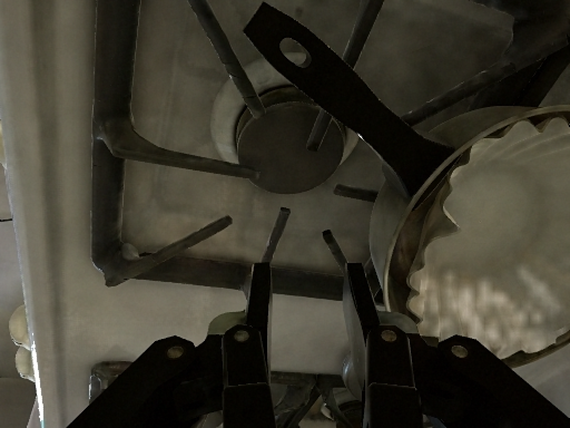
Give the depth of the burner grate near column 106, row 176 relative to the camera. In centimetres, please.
26.8

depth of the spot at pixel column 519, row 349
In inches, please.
10.9

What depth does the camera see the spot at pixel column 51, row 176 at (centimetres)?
27.3

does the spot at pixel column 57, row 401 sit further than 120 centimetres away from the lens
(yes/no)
no

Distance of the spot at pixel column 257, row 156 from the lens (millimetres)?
278

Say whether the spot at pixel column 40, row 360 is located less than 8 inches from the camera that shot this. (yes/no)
no

